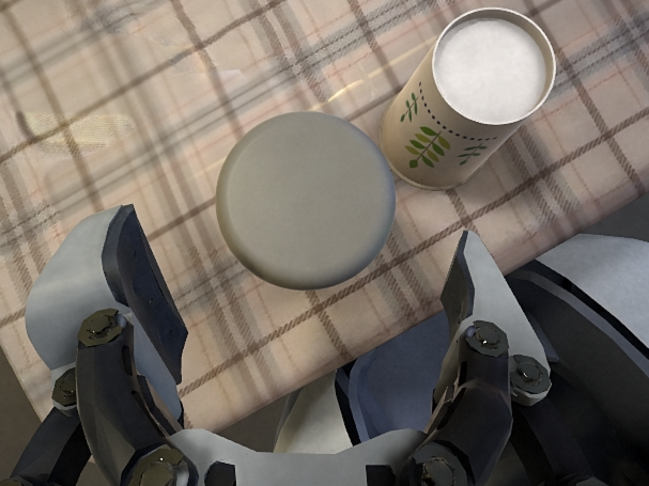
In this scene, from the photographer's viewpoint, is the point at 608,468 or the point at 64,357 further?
the point at 608,468

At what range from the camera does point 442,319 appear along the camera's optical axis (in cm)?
48.5

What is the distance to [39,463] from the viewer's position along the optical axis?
0.239 ft

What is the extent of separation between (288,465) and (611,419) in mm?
552

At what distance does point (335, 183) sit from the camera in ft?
0.44

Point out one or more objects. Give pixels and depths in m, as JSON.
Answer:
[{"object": "paper cup", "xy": [498, 59], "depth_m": 0.162}]

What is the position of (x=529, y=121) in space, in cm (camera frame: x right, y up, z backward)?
(13.2, 7.9, -24.1)

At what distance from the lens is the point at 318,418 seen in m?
0.39

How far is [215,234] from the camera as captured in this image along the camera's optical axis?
234mm

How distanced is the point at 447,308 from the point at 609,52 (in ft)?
0.80

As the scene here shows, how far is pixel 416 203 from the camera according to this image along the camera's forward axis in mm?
236

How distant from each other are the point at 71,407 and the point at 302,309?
0.16 metres

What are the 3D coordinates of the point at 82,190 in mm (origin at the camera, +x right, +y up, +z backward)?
(-157, 34, -235)

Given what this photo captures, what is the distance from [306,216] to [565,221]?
0.620ft

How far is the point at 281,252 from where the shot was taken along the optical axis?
5.19 inches

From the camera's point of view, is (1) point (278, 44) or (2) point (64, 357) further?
(1) point (278, 44)

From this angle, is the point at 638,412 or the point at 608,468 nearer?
the point at 638,412

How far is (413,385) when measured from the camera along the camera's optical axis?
47.8 cm
